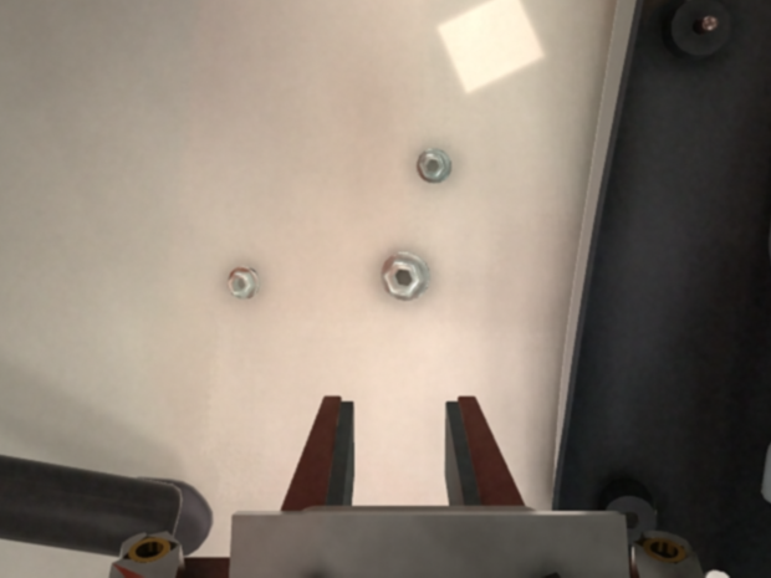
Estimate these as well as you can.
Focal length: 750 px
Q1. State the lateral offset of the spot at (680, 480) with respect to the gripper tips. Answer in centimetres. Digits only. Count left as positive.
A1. -10.4

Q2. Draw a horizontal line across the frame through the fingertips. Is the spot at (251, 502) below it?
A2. yes

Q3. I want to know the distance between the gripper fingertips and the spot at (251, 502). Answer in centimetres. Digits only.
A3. 15.7

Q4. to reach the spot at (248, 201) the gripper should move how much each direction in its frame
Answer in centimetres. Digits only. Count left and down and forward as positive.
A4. (+6.0, -3.6, +13.5)

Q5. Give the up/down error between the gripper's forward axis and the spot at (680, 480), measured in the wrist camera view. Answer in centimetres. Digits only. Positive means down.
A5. +5.8

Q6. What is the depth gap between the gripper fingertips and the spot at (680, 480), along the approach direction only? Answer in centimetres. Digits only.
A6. 8.5

